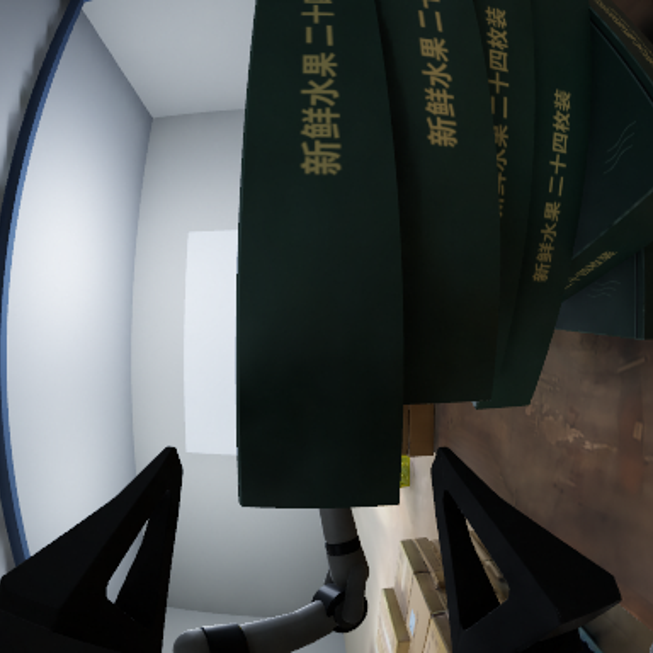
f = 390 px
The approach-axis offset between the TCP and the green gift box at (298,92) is 107 millimeters.
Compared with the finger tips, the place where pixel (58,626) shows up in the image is lower.
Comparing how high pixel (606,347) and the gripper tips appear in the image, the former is higher.
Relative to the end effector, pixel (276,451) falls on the left.
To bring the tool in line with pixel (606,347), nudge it right.
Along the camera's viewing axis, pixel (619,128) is 195 millimeters out.
